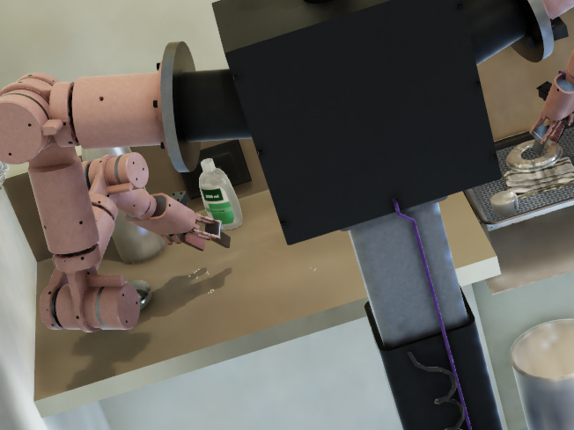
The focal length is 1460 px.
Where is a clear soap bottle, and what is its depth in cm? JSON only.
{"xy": [220, 209], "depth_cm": 266.5}
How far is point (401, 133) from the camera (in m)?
1.833
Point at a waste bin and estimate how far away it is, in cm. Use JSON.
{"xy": [551, 383], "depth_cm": 289.7}
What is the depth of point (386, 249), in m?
1.951
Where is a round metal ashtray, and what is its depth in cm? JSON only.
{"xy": [527, 166], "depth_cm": 259.6}
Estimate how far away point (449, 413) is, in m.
2.097
